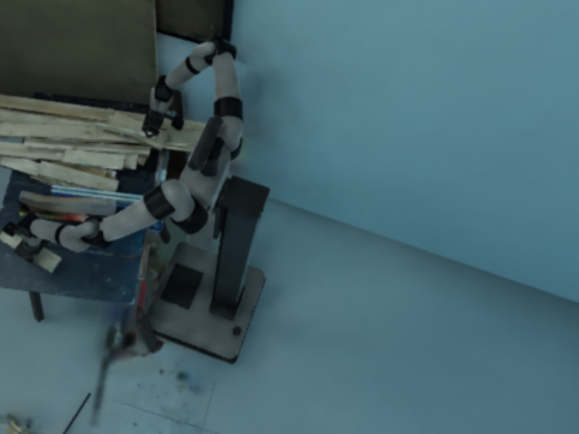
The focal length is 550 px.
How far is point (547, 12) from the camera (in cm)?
162.2
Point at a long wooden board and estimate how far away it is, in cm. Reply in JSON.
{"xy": [70, 110], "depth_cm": 230.3}
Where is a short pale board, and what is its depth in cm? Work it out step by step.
Location: (78, 156)
Opposite edges: (63, 155), (123, 162)
Apparent size = √((123 − 63)² + (162 − 155)²) = 60 px
True size ≈ 23.9 cm
Depth = focal length × true size / apparent size = 550 × 23.9 / 60 = 219.1 cm
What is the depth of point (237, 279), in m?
2.179
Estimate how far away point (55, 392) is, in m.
2.618
